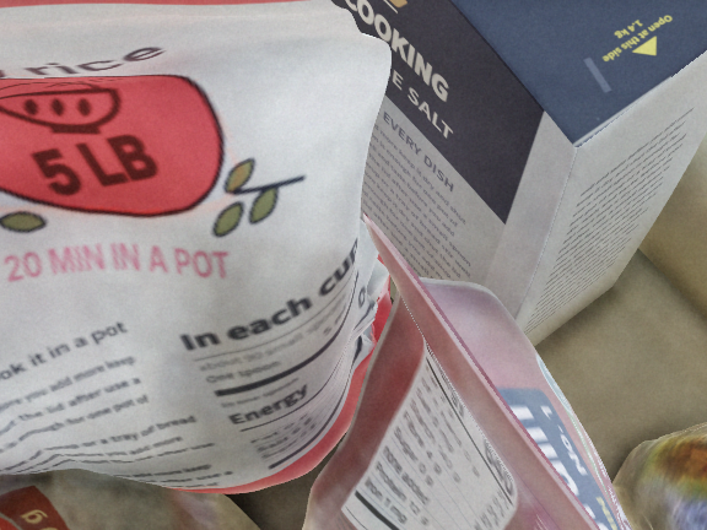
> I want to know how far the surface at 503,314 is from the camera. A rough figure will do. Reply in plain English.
Looking through the camera, the surface at 503,314 is about 10 inches away.
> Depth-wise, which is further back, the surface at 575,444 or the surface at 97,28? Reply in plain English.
Checking the surface at 575,444 against the surface at 97,28, the farther from the camera turns out to be the surface at 575,444.
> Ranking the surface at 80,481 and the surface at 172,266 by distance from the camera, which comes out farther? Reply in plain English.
Between the surface at 80,481 and the surface at 172,266, the more distant from the lens is the surface at 80,481.
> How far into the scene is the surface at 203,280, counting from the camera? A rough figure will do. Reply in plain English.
From the viewpoint of this photo, the surface at 203,280 is 11 inches away.
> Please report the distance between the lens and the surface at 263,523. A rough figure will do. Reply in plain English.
The camera sees the surface at 263,523 at a depth of 15 inches.
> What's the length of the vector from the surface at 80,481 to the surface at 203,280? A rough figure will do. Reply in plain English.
distance from the surface at 80,481 to the surface at 203,280 is roughly 3 inches
